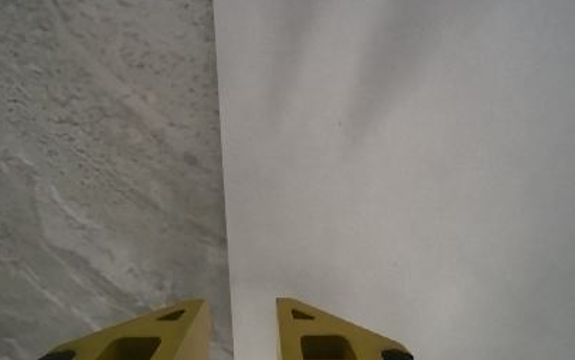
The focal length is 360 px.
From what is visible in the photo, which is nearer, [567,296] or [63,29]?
[63,29]

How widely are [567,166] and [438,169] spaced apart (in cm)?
3.5

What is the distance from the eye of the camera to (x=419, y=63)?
94 mm

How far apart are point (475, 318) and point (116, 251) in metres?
0.12

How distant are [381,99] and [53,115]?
89mm

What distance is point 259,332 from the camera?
11.7 centimetres

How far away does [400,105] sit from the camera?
3.81 inches

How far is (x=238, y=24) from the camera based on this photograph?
0.09m

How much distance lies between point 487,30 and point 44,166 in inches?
4.85

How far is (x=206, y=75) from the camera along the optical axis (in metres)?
0.10

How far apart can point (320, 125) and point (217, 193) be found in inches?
1.40

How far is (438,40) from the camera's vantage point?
0.304ft

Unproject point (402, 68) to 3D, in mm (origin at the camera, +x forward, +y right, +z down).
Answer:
(94, 29, -27)

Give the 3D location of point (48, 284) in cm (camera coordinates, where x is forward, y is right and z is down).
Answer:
(11.3, -7.9, 3.5)

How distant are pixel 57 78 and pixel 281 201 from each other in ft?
0.22

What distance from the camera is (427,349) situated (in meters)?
0.12

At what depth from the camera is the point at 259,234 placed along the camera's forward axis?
4.19 inches

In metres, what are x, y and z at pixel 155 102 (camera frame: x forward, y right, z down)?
(0.098, -0.036, -0.020)

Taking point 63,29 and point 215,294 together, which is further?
point 215,294

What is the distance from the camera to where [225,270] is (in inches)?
4.42
